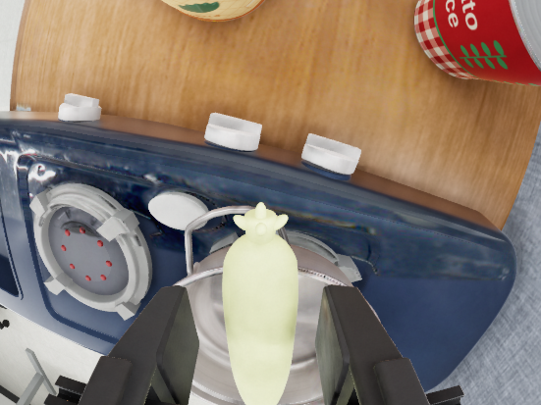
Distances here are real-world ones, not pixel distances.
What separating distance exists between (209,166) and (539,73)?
0.472 ft

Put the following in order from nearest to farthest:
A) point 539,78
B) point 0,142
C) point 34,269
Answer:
point 539,78
point 0,142
point 34,269

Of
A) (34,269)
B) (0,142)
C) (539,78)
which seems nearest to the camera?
(539,78)

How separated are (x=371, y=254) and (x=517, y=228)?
14.7 cm

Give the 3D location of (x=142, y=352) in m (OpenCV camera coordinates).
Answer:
(-0.029, 0.033, 0.053)

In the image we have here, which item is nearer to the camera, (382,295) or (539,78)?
(539,78)

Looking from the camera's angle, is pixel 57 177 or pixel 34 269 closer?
pixel 57 177

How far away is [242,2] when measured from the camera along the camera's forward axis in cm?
11.2

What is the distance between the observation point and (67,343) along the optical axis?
4.174 feet

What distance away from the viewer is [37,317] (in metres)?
0.163

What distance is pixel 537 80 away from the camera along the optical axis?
0.073 m

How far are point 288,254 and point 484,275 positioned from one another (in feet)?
0.482

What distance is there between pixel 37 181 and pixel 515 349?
1.091 ft

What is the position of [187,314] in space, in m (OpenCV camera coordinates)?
(-0.024, 0.033, 0.076)

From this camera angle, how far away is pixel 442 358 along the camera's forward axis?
165 mm

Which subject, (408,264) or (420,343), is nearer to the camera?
(408,264)

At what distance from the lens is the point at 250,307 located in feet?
0.244

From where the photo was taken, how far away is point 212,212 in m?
0.088

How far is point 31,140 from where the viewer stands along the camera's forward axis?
11.3 centimetres

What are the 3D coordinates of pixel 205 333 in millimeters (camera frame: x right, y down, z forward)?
(-36, 72, 142)

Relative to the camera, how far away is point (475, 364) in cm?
16.5

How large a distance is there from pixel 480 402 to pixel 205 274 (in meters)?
0.235

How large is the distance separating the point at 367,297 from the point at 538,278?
13.7cm
